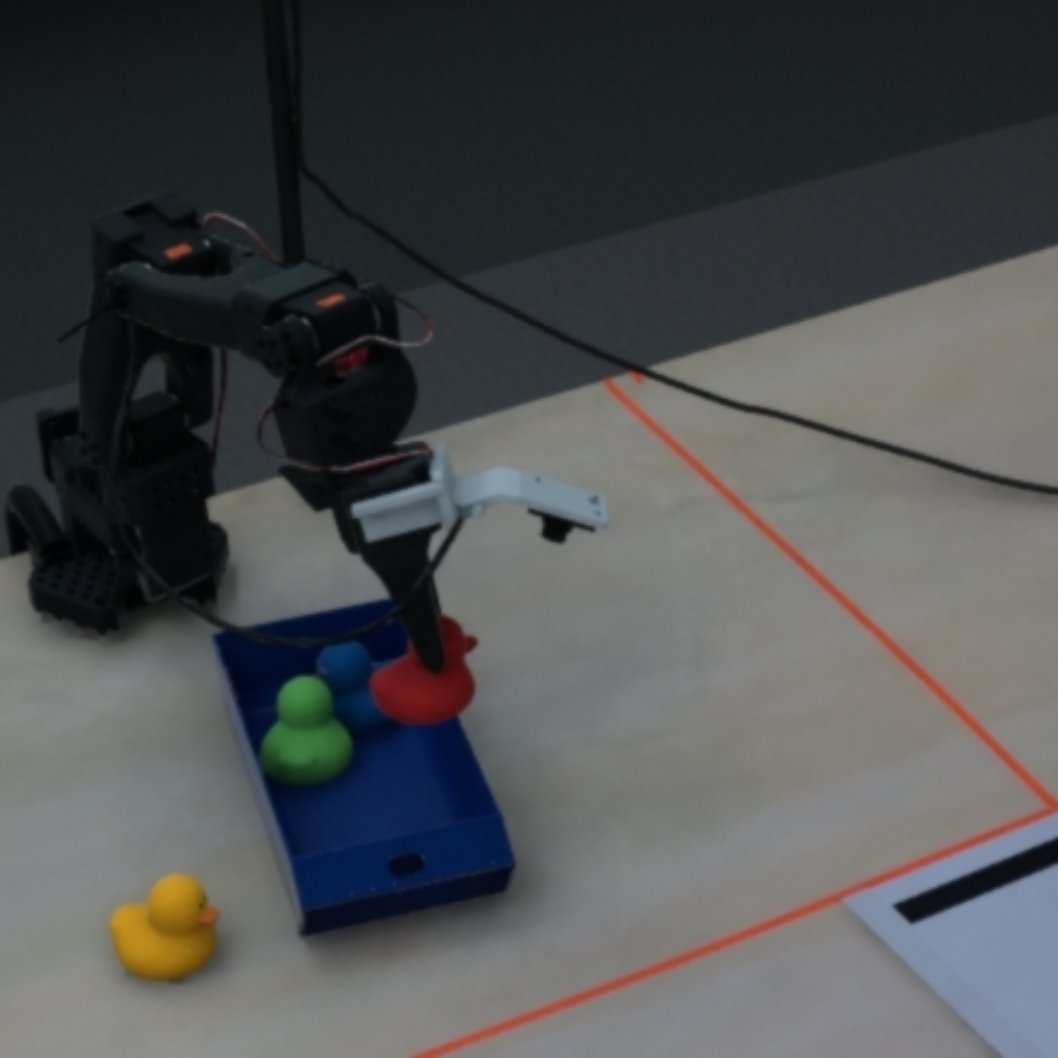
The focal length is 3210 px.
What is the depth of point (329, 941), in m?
1.471
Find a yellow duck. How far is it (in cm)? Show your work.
Location: (147, 934)
Endpoints: (122, 965), (208, 904)
Apparent size = √((208 − 122)² + (965 − 904)²) = 105 px
Actual size ≈ 4.9 cm
Distance = focal length × actual size ÷ apparent size = 3210 × 4.9 ÷ 105 = 149.8 cm
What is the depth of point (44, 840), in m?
1.549
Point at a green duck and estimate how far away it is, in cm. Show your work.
Location: (305, 708)
Endpoints: (280, 693), (320, 784)
Apparent size = √((320 − 280)² + (784 − 693)²) = 99 px
Actual size ≈ 4.9 cm
Distance = focal length × actual size ÷ apparent size = 3210 × 4.9 ÷ 99 = 158.9 cm
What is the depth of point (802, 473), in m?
1.799
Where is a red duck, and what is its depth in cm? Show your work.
Location: (437, 692)
Endpoints: (393, 717), (474, 636)
Apparent size = √((474 − 393)² + (717 − 636)²) = 115 px
Actual size ≈ 5.4 cm
Distance = focal length × actual size ÷ apparent size = 3210 × 5.4 ÷ 115 = 150.7 cm
